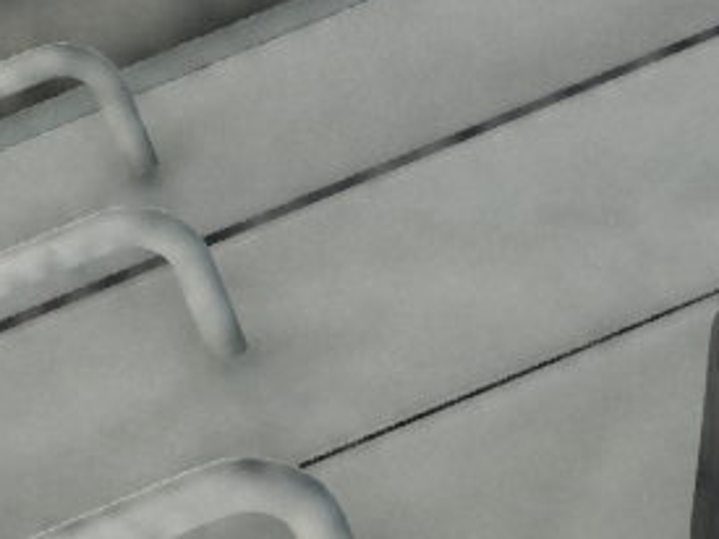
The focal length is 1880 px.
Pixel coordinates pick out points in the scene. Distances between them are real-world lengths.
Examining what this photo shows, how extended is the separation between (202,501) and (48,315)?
12.1cm

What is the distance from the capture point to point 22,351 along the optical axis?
0.317 meters

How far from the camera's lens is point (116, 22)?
410 mm

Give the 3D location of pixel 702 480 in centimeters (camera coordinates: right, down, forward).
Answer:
(2.4, 1.5, 13.4)

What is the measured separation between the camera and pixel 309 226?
32.3 cm

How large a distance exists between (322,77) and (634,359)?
0.434 ft

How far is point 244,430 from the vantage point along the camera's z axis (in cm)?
27.5

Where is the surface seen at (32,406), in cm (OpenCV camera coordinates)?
(-5.2, 2.2, 30.0)

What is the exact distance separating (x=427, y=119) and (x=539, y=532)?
4.88 inches

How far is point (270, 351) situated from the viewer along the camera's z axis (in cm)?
29.2

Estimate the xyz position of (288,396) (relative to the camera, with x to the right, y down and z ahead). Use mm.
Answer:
(-10, 19, 279)

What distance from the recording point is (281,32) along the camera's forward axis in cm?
40.1

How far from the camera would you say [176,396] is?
0.289 meters

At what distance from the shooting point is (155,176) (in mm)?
358

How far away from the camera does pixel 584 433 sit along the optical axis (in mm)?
249
